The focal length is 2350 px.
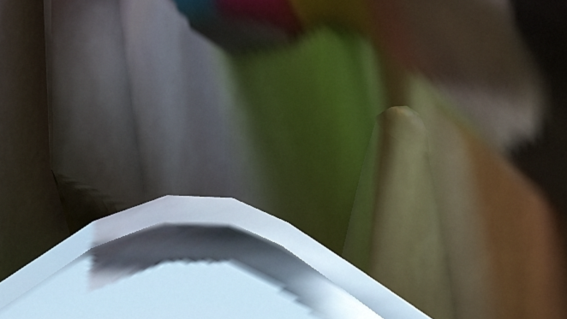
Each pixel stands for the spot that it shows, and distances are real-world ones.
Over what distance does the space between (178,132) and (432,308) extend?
0.513 ft

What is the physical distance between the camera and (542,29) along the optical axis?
58.0 centimetres

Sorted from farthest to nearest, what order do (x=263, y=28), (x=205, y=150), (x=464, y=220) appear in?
1. (x=205, y=150)
2. (x=263, y=28)
3. (x=464, y=220)

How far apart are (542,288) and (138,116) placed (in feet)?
0.828

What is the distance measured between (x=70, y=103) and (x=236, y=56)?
0.411ft

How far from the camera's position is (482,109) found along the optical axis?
618mm

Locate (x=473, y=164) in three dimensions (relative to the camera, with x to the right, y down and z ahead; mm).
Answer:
(51, 1, 633)

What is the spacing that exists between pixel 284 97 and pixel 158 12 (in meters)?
0.071

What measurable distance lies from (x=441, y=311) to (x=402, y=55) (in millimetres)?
77

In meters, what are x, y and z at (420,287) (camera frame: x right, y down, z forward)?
(0.040, 0.037, 0.677)

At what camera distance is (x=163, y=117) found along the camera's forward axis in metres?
0.809

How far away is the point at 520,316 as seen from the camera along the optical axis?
0.637 m

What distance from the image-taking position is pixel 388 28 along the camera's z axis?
2.161ft

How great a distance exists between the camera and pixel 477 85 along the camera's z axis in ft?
2.023

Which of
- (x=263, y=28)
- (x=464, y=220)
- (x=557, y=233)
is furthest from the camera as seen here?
(x=263, y=28)

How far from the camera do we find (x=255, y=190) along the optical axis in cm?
77.2

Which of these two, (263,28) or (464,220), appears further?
(263,28)

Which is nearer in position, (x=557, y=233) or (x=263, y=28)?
(x=557, y=233)

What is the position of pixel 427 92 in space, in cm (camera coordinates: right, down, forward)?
(4.0, -1.8, 64.7)

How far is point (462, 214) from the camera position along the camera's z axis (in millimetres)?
649

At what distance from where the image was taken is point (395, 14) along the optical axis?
0.652m

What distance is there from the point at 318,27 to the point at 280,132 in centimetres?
5.5
